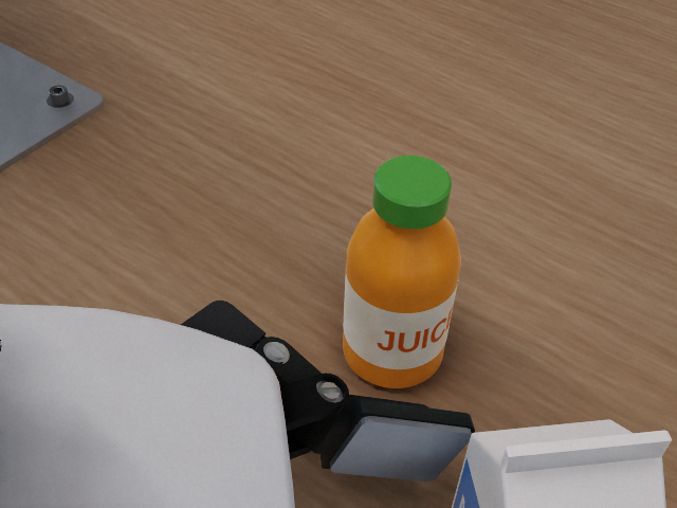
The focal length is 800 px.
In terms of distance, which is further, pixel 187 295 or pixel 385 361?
pixel 187 295

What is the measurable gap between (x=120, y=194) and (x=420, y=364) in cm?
18.2

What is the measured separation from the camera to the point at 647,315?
35.2 cm

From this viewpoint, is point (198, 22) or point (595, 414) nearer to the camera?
point (595, 414)

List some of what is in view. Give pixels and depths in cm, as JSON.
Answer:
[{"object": "toy juice bottle", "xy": [382, 251], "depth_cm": 27.4}]

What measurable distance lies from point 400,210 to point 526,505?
0.336ft

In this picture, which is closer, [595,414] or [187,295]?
[595,414]

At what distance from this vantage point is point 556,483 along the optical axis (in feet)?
0.652

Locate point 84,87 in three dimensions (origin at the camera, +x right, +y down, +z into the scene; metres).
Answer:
(-0.145, -0.095, 0.454)

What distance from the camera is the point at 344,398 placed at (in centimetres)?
24.1

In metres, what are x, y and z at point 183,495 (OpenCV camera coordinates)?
(-0.035, 0.055, 0.180)

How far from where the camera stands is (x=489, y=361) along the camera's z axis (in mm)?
333

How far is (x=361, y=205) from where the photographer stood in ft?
1.303

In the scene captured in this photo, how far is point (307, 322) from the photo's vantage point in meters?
0.345

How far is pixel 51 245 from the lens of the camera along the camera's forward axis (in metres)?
0.373

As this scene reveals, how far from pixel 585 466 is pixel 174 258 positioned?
22.5 centimetres

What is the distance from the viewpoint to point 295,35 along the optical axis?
0.506 meters

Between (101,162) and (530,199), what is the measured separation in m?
0.222
